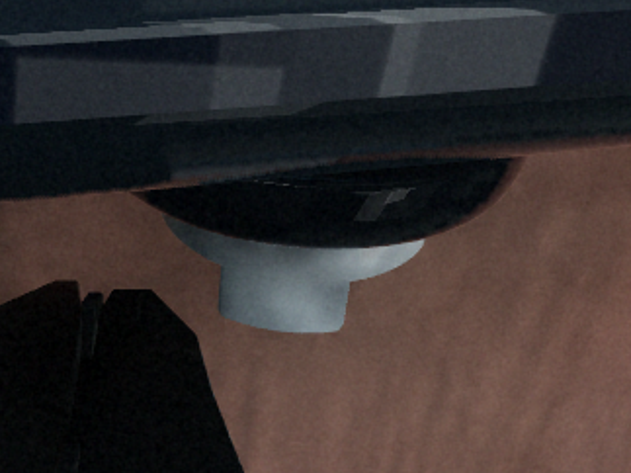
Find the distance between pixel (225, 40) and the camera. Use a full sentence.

The camera sees pixel (225, 40) at a depth of 5.9 centimetres.

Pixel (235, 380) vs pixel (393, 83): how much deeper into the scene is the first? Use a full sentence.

With pixel (393, 83) set to zero depth, pixel (235, 380) sits at 6.7 centimetres.

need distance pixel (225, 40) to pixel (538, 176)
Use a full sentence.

The real-world distance between pixel (225, 40) and pixel (538, 176) is approximately 7.9 centimetres.

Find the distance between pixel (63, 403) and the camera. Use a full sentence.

Pixel (63, 403) has a depth from the camera of 7.2 centimetres.

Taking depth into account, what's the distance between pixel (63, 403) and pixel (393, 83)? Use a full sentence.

The Euclidean distance from pixel (63, 403) to pixel (393, 83) measures 3.4 centimetres.

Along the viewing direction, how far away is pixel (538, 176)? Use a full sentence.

Pixel (538, 176) appears at a camera distance of 13.0 centimetres.

